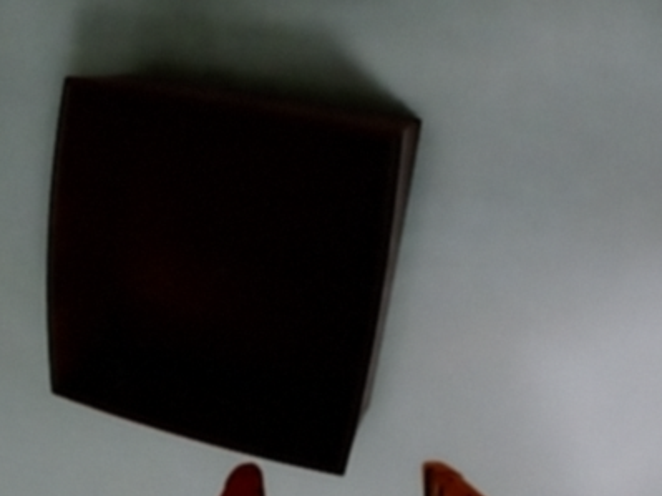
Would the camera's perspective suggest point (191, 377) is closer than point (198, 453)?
Yes

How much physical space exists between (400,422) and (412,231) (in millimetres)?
83

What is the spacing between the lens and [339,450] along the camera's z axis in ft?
0.674

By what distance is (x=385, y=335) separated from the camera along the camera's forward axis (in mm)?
235

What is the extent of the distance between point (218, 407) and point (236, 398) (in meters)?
0.010

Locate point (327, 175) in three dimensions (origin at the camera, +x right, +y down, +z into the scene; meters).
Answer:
(-0.001, -0.027, 0.220)

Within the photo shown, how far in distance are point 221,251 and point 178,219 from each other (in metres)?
0.022

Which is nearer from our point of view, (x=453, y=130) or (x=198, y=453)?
(x=453, y=130)

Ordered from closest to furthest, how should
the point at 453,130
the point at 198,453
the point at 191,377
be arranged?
the point at 453,130 → the point at 191,377 → the point at 198,453

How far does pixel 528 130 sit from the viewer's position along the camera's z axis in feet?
0.677

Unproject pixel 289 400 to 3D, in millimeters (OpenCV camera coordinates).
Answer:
(-17, 62, 235)

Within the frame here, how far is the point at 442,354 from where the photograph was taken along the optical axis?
23.3 centimetres

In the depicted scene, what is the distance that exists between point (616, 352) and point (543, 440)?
49 millimetres

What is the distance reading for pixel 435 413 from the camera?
9.46 inches

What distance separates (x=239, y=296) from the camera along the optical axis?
0.239 metres

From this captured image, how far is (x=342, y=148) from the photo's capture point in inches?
8.55

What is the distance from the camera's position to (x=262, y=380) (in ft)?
0.809

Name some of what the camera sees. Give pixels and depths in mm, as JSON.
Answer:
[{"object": "dark red box", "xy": [271, 330], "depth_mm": 240}]
